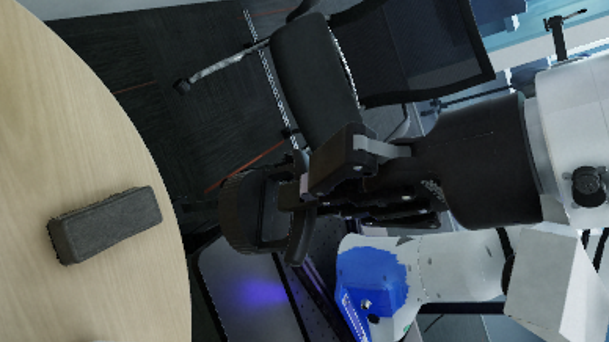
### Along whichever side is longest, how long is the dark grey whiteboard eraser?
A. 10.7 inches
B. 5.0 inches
B. 5.0 inches

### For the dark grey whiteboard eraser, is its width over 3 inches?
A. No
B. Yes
A. No

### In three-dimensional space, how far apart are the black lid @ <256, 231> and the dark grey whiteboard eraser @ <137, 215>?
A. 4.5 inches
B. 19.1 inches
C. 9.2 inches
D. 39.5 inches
C. 9.2 inches

